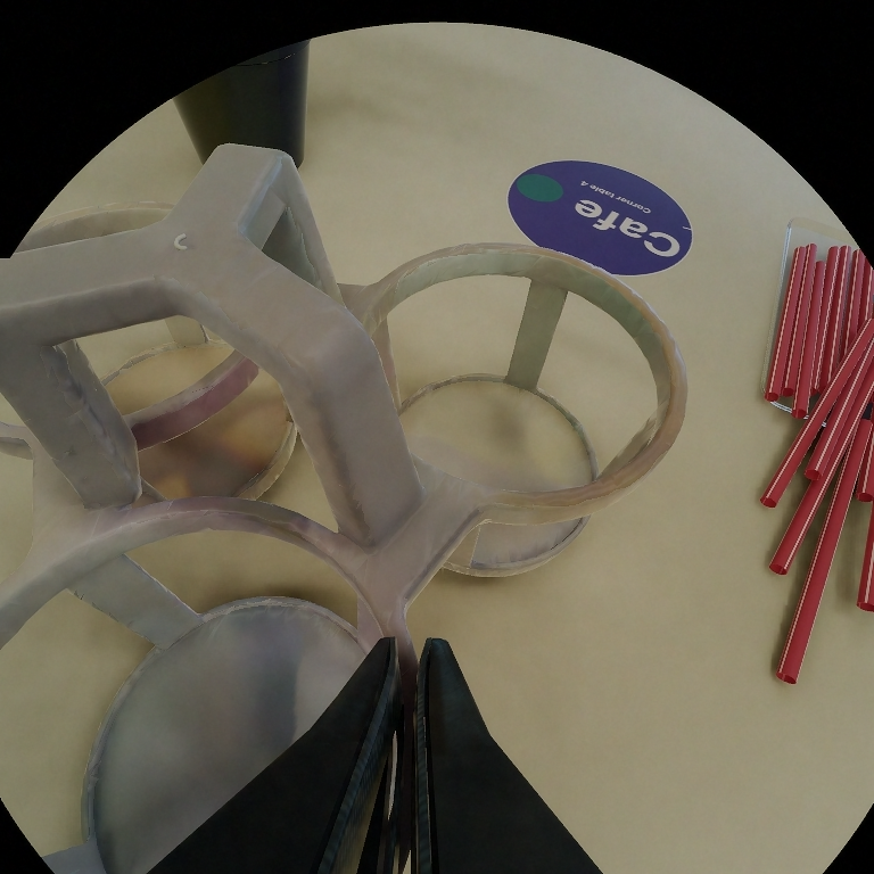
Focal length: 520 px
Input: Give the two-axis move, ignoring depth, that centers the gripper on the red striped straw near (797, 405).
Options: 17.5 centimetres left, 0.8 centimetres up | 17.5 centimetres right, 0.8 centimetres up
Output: 17.5 centimetres right, 0.8 centimetres up
